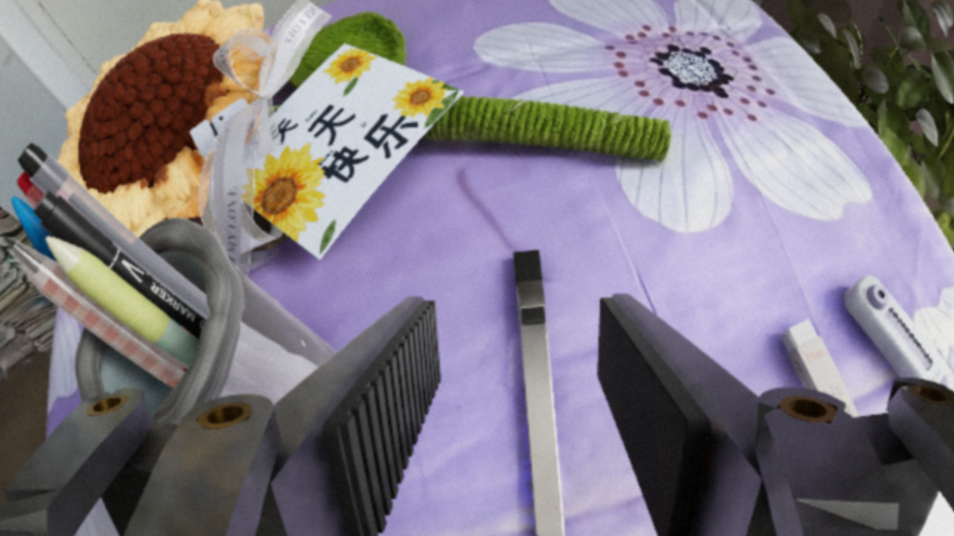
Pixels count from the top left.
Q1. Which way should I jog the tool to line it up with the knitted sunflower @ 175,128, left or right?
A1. Left

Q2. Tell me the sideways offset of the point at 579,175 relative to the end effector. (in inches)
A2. 1.2 inches right

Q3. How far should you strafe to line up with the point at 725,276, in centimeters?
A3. 9.6 centimeters right

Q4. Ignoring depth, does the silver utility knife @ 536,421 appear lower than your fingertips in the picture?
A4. Yes

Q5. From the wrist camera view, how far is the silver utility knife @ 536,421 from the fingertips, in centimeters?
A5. Around 8.0 centimeters

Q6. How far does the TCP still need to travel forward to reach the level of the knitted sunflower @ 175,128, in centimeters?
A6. Around 12.8 centimeters

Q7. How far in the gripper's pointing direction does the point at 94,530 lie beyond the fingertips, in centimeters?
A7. Around 3.0 centimeters

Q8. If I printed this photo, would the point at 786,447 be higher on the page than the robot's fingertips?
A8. No

